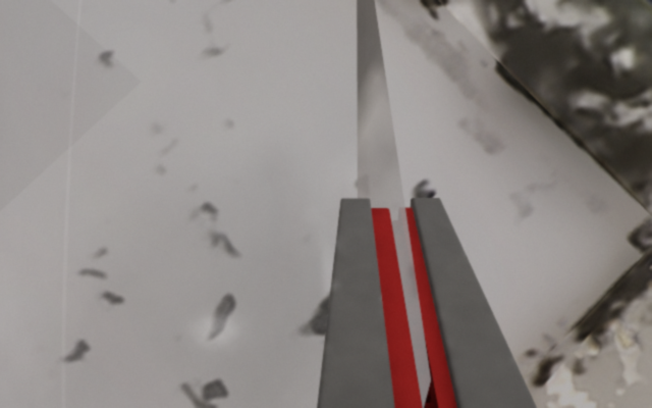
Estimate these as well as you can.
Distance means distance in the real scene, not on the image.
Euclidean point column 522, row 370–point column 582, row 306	4 cm.
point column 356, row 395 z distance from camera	6 cm.
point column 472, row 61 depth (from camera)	25 cm.
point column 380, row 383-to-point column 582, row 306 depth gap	19 cm.
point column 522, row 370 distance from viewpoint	25 cm.
